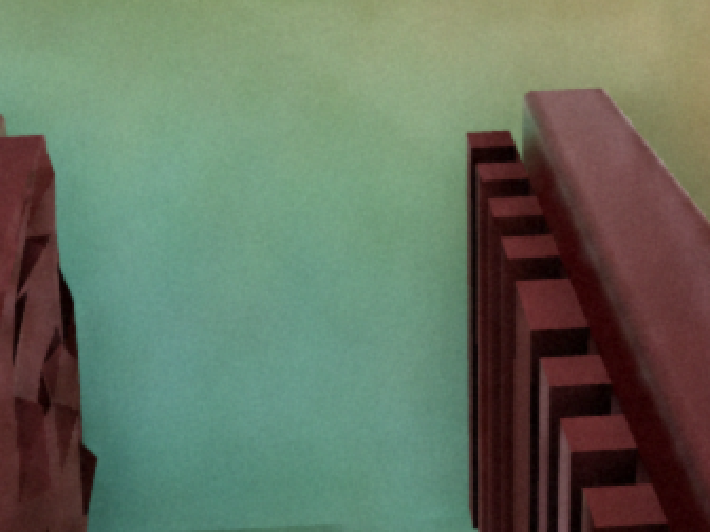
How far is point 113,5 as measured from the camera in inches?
4.25

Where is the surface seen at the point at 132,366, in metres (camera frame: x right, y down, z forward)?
(-0.013, 0.006, 0.096)

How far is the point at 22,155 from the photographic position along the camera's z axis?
0.236 ft

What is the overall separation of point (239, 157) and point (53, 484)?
0.037 m

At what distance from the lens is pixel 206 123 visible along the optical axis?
10.4 cm

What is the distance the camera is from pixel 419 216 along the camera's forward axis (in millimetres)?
101

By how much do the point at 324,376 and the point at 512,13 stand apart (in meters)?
0.029

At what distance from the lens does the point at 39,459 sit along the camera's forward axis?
0.064 meters

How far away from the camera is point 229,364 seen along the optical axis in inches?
3.80

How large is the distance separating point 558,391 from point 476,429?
0.026 meters

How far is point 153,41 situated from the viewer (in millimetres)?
107

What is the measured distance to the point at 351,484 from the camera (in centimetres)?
9.3

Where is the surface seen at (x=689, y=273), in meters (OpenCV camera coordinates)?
(0.012, 0.000, 0.057)

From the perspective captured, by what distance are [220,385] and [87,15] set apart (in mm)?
28

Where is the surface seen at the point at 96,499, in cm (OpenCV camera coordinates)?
(-1.4, 1.3, 9.3)

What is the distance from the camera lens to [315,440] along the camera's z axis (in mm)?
94
